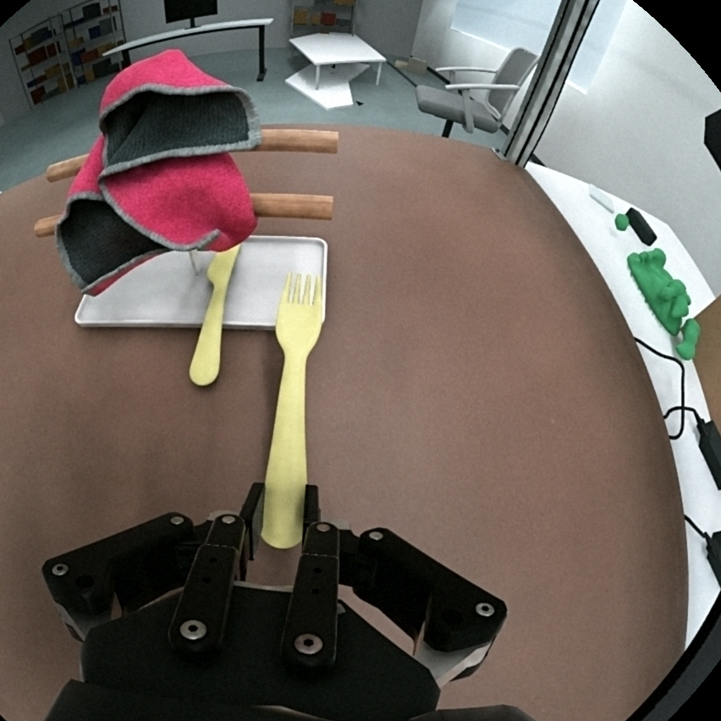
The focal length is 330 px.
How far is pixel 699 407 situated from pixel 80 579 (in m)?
0.705

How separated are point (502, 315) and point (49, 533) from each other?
1.496 ft

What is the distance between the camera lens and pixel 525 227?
0.412m

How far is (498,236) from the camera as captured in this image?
384 millimetres

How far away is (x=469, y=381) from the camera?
0.895ft

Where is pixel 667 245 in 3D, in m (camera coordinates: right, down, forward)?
(0.865, -0.328, 0.611)

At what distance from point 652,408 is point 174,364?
527mm

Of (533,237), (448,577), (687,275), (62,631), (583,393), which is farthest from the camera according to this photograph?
(687,275)

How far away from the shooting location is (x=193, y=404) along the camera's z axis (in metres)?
0.224

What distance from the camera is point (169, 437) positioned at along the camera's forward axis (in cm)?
20.9

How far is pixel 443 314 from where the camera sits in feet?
0.992

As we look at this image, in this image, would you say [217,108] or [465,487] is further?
[465,487]

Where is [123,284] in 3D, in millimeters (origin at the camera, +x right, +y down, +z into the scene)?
(-229, -78, 260)

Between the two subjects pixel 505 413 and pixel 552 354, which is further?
pixel 552 354

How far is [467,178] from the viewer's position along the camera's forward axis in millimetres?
450

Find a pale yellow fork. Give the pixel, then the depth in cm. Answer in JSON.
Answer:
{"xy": [286, 448], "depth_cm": 15.6}

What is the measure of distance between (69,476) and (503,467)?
0.347 m

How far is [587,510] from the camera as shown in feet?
0.762

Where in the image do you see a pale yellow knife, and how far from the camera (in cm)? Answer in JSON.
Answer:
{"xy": [207, 358], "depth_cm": 22.5}
